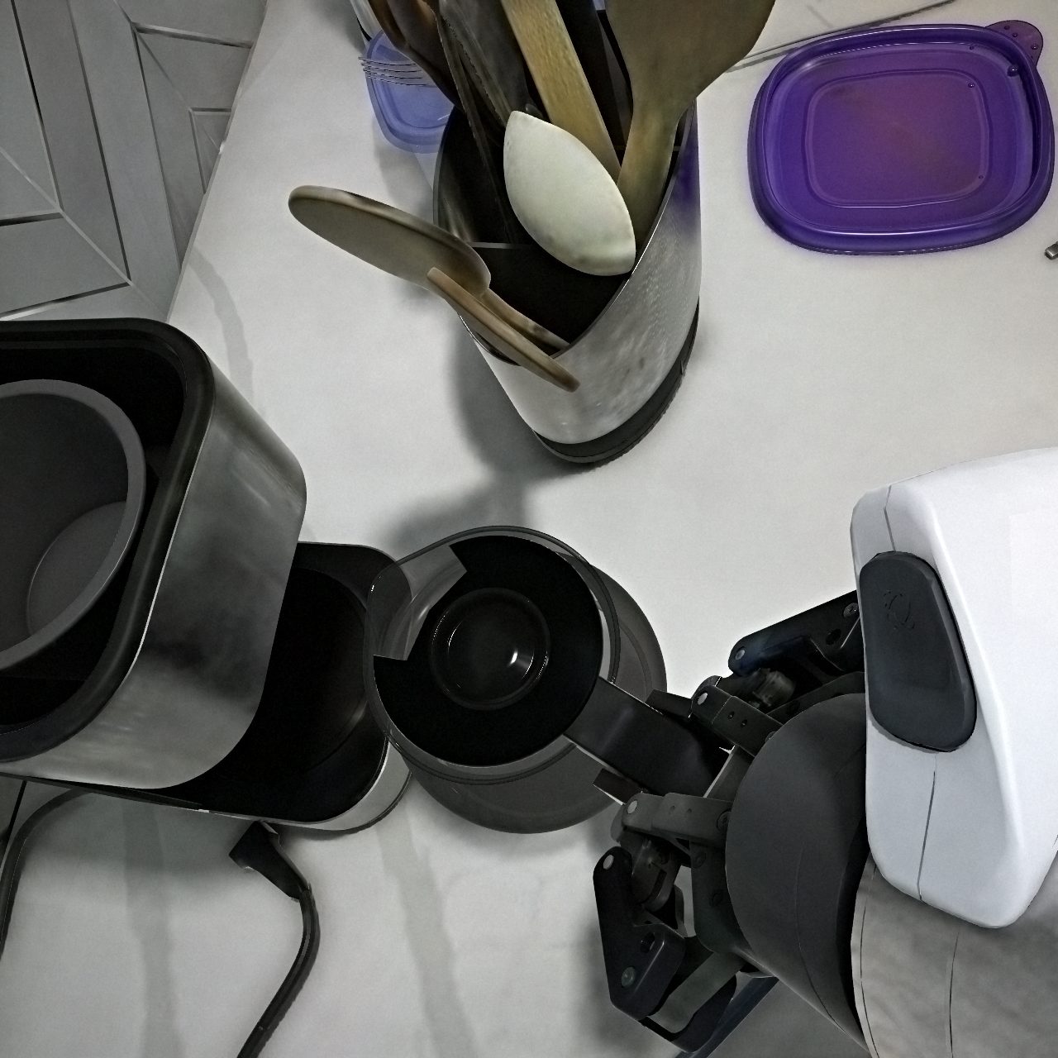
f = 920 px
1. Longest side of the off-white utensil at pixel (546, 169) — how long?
Probably 7.9 cm.
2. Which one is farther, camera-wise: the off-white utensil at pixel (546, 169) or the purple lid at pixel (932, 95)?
the purple lid
